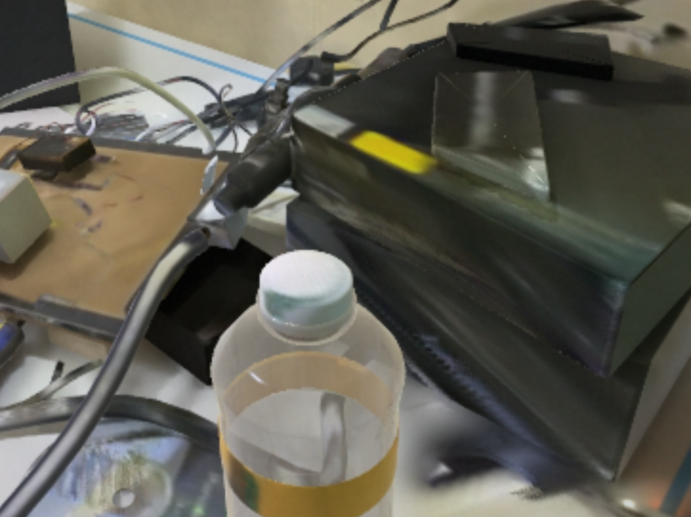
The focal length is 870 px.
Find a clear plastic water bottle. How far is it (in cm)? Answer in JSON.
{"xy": [300, 464], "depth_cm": 32.0}
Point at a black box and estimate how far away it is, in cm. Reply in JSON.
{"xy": [449, 138], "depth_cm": 48.1}
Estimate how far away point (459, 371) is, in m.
0.516
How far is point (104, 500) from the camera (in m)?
0.478
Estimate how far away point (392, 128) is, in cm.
52.0
